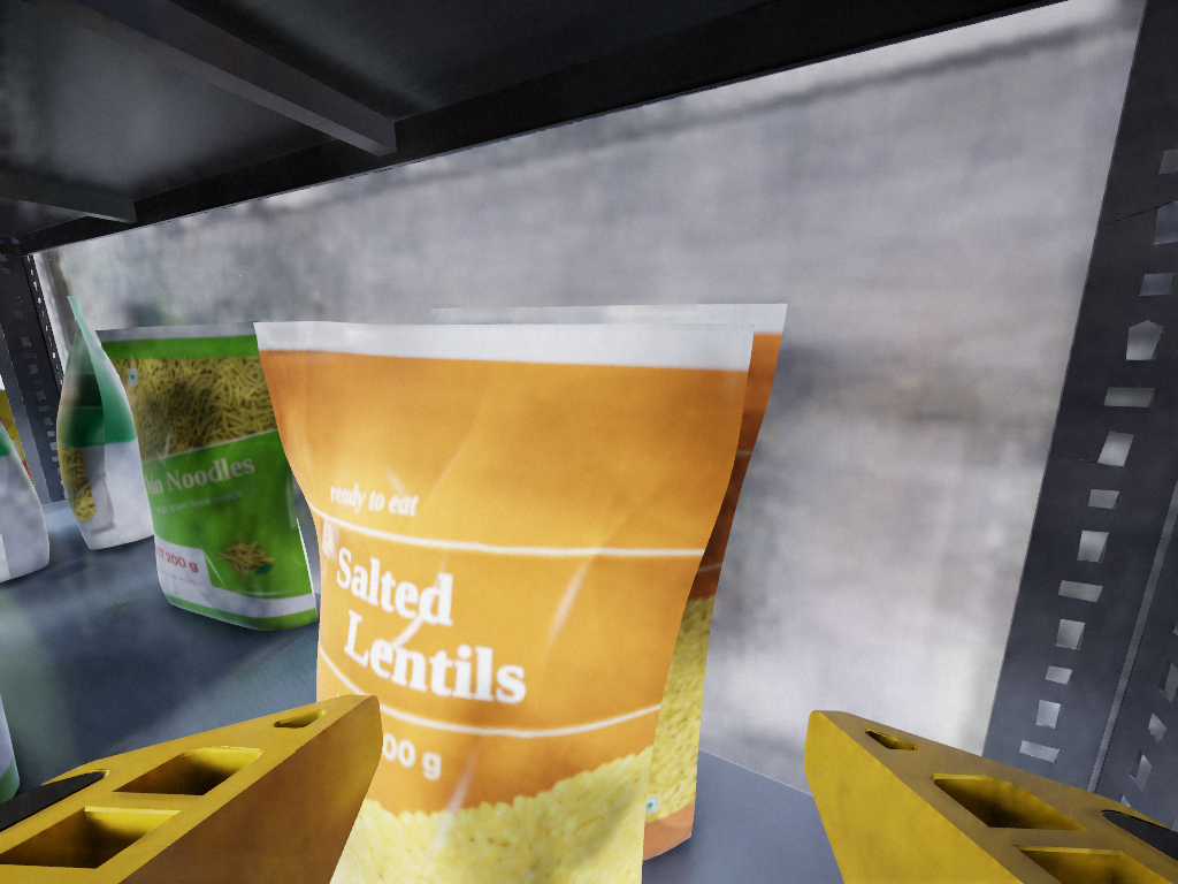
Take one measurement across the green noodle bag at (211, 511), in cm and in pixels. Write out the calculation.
True size ≈ 25.3 cm
Edge pixels: (186, 325), (226, 622)
Size in pixels = sqrt((226 - 186)^2 + (622 - 325)^2) = 300 px
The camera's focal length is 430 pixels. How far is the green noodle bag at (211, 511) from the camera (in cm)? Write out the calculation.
Distance = focal length * true size / size in pixels = 430 * 25.3 / 300 = 36.3 cm
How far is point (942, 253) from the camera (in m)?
0.199
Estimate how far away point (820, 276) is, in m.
0.222
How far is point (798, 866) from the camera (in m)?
0.205
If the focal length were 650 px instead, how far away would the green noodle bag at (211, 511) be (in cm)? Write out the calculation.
Distance = focal length * true size / size in pixels = 650 * 25.3 / 300 = 54.8 cm
